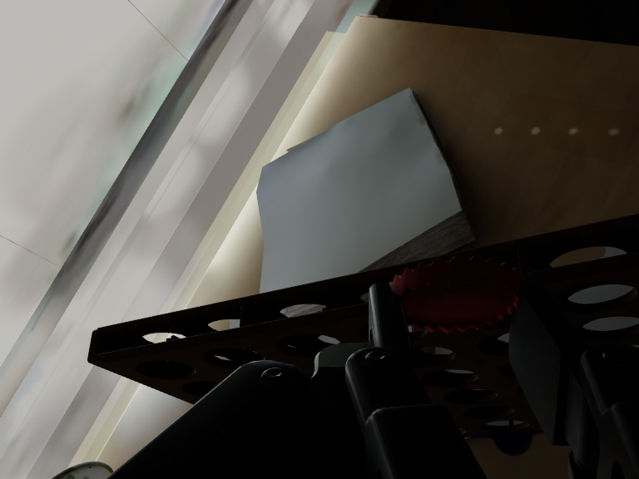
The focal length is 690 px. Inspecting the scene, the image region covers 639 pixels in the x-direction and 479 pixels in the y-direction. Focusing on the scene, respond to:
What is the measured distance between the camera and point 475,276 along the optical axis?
0.150 m

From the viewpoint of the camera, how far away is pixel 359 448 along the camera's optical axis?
122 millimetres

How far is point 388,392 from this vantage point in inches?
4.45

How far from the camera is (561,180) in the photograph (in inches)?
19.51

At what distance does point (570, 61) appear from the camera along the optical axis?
53.6cm

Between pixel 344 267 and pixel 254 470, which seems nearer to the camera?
pixel 254 470

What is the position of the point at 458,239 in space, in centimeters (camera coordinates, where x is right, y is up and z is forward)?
(9.8, 0.0, 48.7)

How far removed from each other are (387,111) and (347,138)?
0.041m

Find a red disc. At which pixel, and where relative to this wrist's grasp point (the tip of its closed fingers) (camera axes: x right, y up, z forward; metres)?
[463,288], offset (0.000, 0.008, -0.013)

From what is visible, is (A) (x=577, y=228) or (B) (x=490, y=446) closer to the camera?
(A) (x=577, y=228)

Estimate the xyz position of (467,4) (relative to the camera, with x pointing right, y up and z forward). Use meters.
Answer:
(0.198, 0.315, 0.926)

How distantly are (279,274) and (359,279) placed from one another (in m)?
0.329

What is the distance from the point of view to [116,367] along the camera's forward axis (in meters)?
0.291

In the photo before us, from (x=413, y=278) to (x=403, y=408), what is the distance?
0.057m

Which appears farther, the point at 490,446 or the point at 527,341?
the point at 490,446

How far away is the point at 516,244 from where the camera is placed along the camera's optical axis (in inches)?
8.63

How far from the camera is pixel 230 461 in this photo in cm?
10.2

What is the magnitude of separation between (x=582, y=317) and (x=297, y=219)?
14.43 inches
